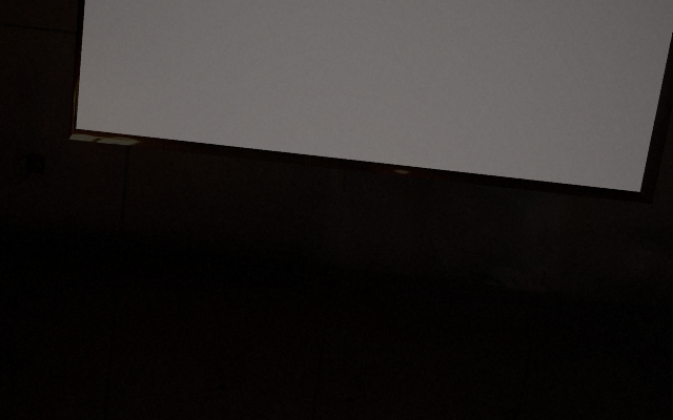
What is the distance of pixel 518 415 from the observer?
288.6 cm

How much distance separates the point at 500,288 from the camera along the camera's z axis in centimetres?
279.4

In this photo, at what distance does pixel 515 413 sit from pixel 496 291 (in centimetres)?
30.6

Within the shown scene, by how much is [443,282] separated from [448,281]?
1.2 cm

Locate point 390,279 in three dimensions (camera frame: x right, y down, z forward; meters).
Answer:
(0.120, 0.155, 2.775)

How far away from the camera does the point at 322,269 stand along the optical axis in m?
2.760

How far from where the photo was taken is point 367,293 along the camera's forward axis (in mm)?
2783

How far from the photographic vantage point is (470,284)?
2.787 meters

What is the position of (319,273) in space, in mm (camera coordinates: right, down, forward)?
(-38, 141, 2764)

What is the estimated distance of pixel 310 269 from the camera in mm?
2759

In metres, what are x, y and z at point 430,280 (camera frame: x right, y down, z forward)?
(0.210, 0.158, 2.780)

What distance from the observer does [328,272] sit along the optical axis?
2.763 m

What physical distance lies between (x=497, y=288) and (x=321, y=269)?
0.399m

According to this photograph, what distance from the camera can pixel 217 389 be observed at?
2.833 m

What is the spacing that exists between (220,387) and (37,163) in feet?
2.134

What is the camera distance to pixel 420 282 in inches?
109.48
